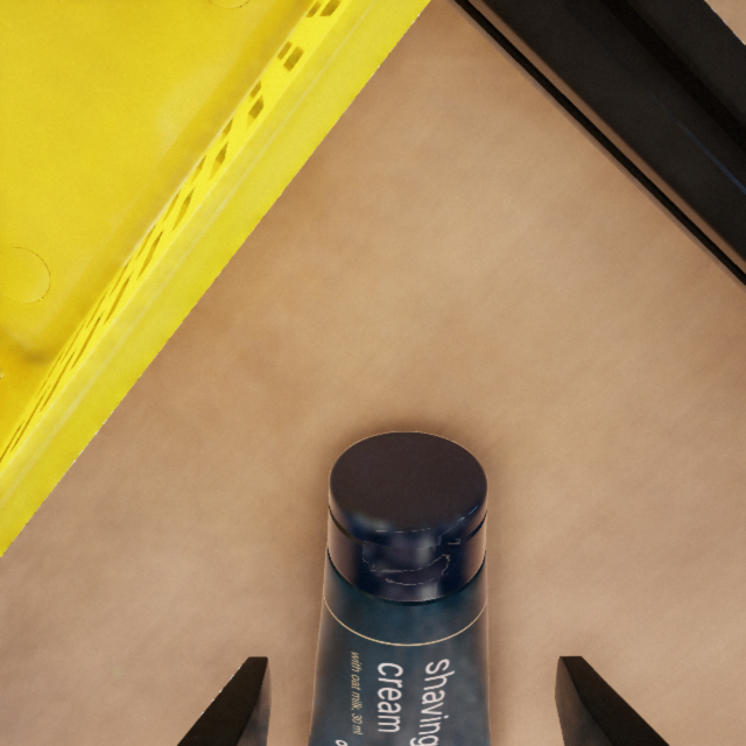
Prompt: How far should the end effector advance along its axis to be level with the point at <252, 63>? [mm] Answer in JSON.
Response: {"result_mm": 15}

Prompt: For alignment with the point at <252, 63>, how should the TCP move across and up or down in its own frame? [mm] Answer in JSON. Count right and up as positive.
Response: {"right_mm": -27, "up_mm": 112}

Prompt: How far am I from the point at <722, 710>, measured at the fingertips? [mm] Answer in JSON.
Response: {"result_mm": 82}

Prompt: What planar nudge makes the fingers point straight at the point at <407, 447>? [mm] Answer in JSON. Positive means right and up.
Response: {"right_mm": -1, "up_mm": 47}

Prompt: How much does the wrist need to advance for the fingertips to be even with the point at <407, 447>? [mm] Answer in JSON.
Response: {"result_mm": 7}

